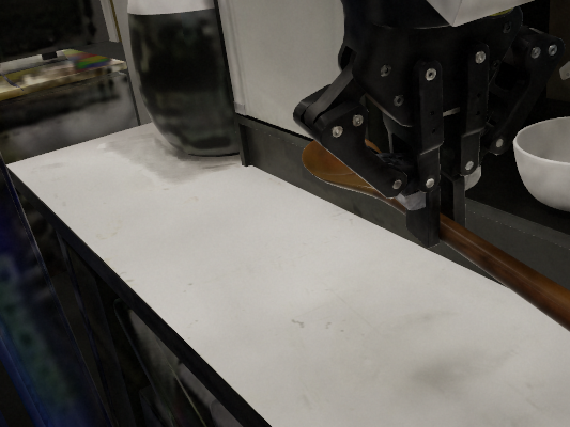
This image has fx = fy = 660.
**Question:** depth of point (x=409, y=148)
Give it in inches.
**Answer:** I'd estimate 13 inches.

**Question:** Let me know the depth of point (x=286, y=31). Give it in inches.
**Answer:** It's about 29 inches away.

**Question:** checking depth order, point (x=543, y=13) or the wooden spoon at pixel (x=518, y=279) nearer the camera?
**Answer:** Looks like the wooden spoon at pixel (x=518, y=279).

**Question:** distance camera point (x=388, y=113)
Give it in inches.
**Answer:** It's about 11 inches away.

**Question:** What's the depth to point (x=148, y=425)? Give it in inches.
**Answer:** It's about 42 inches away.

